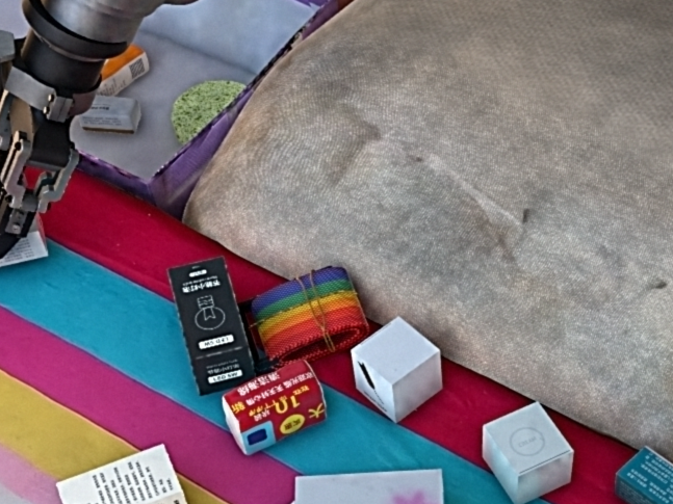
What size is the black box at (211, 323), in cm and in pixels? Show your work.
Real size ≈ 9.1 cm
Edges: (196, 262), (228, 389)
Size in pixels = √((228 - 196)² + (389 - 262)²) = 131 px
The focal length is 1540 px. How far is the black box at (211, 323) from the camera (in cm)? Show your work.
Distance = focal length · real size / size in pixels = 1540 · 9.1 / 131 = 107.0 cm
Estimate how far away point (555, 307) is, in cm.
100.5
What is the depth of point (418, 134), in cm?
106.4
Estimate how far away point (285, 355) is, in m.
1.016
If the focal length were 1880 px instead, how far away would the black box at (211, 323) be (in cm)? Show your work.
Distance = focal length · real size / size in pixels = 1880 · 9.1 / 131 = 130.6 cm
